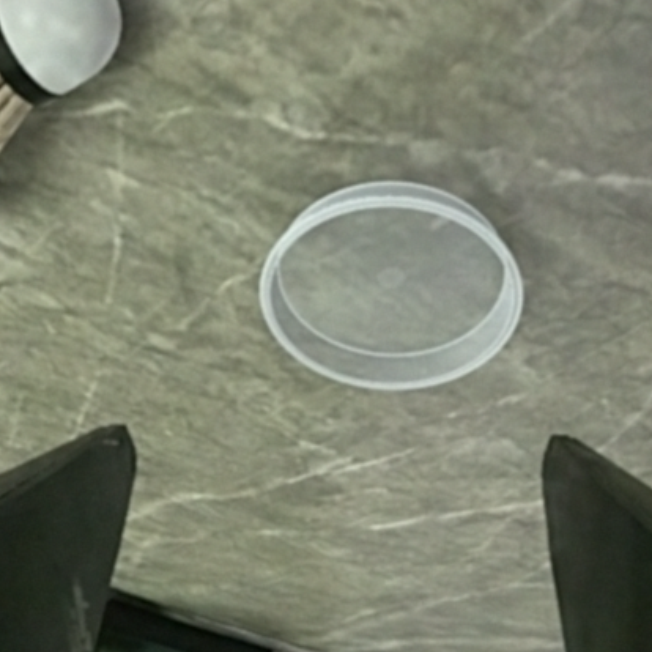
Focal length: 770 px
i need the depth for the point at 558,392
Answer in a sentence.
The camera is separated from the point at 558,392 by 23.3 cm.
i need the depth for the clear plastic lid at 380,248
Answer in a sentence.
The camera is separated from the clear plastic lid at 380,248 by 19.6 cm.
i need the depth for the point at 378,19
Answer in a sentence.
The camera is separated from the point at 378,19 by 15.2 cm.
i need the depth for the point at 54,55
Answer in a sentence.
The camera is separated from the point at 54,55 by 13.5 cm.
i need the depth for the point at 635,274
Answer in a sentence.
The camera is separated from the point at 635,274 by 19.6 cm.
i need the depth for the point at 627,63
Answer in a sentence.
The camera is separated from the point at 627,63 by 15.3 cm.
